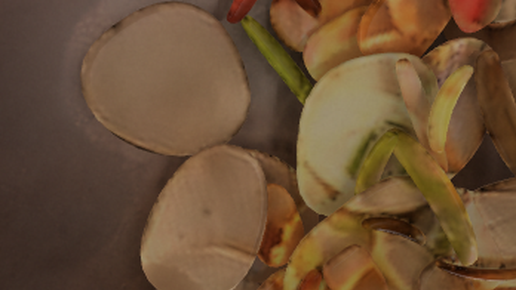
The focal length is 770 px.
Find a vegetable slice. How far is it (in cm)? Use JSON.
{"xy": [186, 99], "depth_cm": 21.9}
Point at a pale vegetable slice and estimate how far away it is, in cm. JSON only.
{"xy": [515, 21], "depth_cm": 22.6}
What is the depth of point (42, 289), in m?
0.232
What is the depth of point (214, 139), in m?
0.226
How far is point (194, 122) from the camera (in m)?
0.222
